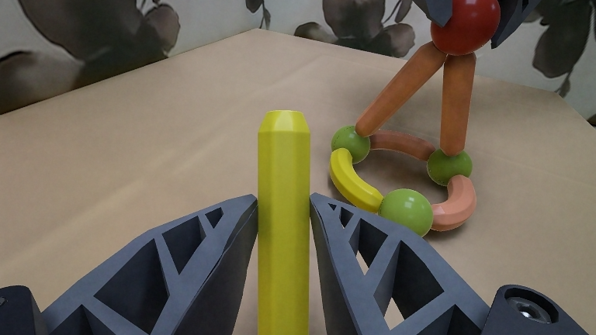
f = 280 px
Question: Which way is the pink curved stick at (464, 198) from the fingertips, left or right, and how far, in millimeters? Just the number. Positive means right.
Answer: 121

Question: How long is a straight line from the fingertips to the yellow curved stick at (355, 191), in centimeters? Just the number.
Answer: 10.0

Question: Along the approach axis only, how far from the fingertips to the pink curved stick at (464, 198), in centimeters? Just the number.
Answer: 8.6

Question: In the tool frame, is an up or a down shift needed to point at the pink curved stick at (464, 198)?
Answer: down

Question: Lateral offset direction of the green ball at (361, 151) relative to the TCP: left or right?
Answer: right

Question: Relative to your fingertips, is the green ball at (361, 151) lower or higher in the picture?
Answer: higher

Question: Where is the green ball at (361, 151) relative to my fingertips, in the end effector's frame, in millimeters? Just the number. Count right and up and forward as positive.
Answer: [57, -24, 132]

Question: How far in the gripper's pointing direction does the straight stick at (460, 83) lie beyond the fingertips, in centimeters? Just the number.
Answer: 9.5

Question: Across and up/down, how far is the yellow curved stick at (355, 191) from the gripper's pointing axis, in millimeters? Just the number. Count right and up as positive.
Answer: [44, -36]

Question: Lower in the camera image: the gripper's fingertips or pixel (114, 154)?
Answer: the gripper's fingertips

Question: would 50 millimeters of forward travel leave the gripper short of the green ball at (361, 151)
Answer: yes

